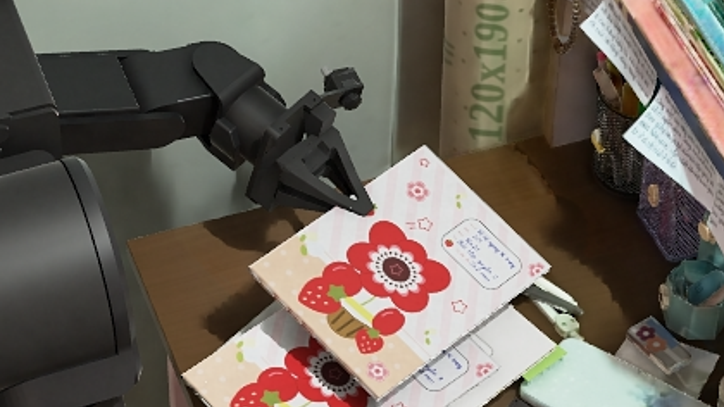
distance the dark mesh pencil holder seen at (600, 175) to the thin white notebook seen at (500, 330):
0.25 m
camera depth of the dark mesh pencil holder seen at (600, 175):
2.43 m
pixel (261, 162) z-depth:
2.24 m
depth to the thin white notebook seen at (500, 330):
2.25 m
